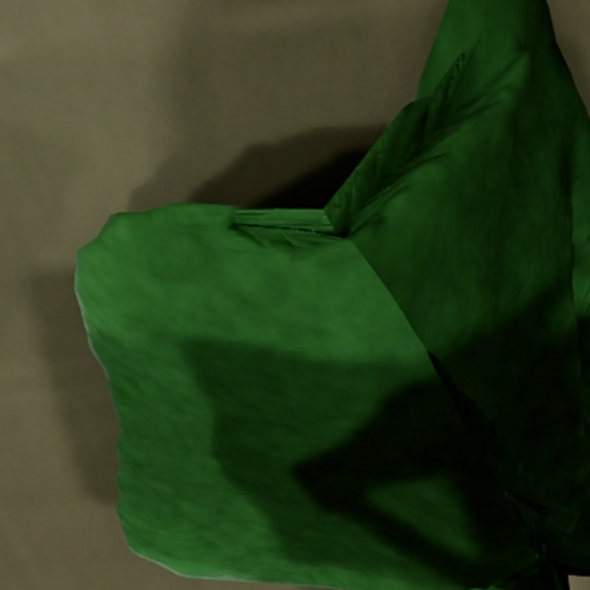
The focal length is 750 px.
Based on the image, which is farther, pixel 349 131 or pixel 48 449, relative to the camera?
pixel 48 449

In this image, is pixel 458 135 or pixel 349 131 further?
pixel 349 131

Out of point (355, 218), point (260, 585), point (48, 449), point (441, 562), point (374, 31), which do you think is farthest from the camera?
point (260, 585)

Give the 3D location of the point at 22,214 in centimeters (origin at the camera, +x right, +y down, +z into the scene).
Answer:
(-5.3, -1.6, 14.9)

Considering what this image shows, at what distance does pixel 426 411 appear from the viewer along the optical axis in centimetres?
10.9

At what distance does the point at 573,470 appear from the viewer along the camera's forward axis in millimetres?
134

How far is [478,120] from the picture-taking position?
0.334 ft

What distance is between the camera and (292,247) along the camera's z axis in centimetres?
9.1

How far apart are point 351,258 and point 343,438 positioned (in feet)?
0.13

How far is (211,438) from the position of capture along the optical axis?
13.7cm

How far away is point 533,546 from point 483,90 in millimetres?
84

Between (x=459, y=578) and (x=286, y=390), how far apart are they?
0.06 metres

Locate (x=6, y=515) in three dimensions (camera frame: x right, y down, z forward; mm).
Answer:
(-76, 58, 208)

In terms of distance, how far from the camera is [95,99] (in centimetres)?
13.3

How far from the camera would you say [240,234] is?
9.6 cm

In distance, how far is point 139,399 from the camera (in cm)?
13.7

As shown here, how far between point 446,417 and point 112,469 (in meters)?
0.11
